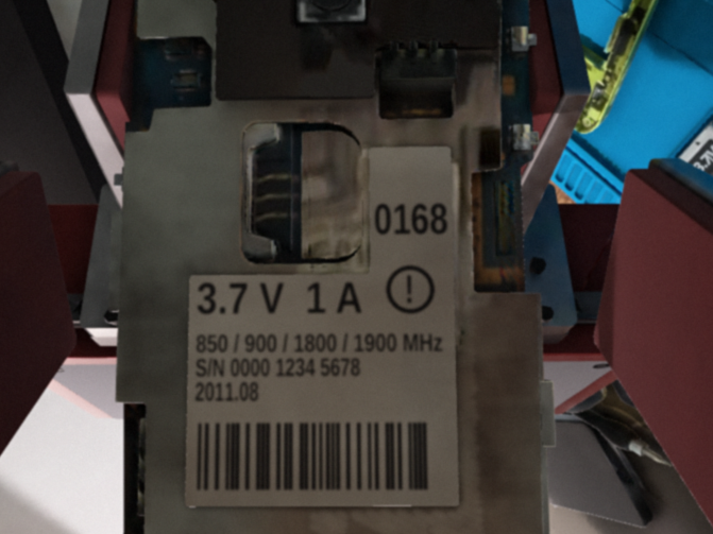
Query: From where this photo was taken, how far away is point [560, 355]? Roughly is fine.
Result: 6 inches.
Query: what is distance of point [495, 135] to the camera
Roughly is fine.
Result: 3 inches.
Query: Estimate how far from the lens point [709, 182] is. Roughly is fine.
Result: 3 inches.
Query: Camera distance of point [305, 413]? Roughly is fine.
Result: 3 inches.
Query: distance camera point [27, 184]
Roughly is fine.
Result: 3 inches.
Query: Compute the depth of point [621, 290] in camera coordinates. Roughly is fine.
Result: 3 inches.
